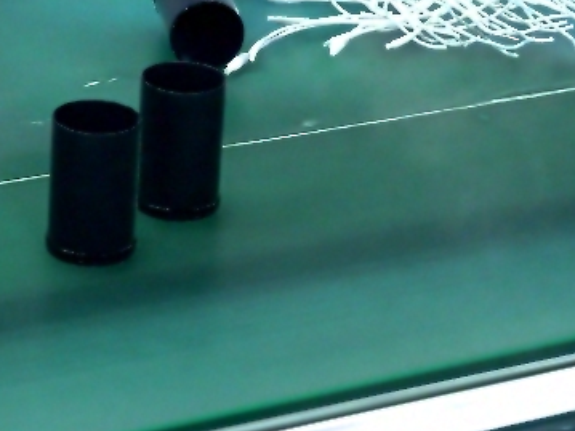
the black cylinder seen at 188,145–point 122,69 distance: 0.29 metres
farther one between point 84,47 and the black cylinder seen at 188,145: Point 84,47
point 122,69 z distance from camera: 2.17 metres
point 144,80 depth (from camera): 1.89 metres
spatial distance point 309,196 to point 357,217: 0.05 metres
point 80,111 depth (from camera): 1.86 metres
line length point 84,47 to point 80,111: 0.36 metres
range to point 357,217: 1.95 metres
